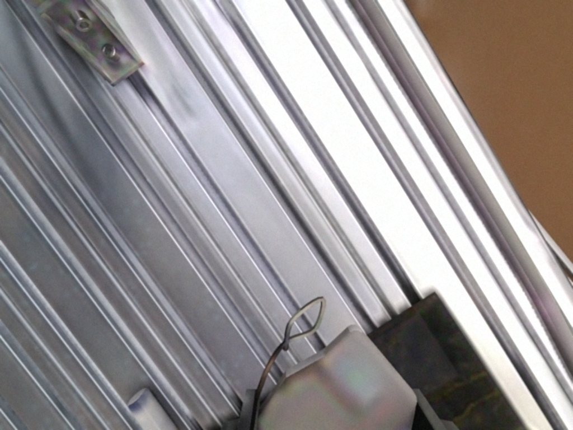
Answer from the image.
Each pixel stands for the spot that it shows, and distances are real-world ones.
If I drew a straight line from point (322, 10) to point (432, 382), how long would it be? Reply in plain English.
Point (322, 10) and point (432, 382) are 0.283 m apart.
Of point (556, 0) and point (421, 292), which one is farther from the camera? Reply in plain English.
Checking point (421, 292) against point (556, 0), the farther from the camera turns out to be point (556, 0).
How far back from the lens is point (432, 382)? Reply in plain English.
Point (432, 382) lies at roughly 0.195 m from the camera.
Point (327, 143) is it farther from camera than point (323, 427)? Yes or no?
yes
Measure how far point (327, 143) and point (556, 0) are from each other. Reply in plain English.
The segment joining point (327, 143) and point (556, 0) has a length of 0.318 m.
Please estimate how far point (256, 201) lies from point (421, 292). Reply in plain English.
The real-world distance between point (256, 201) and point (421, 292) is approximately 0.140 m.
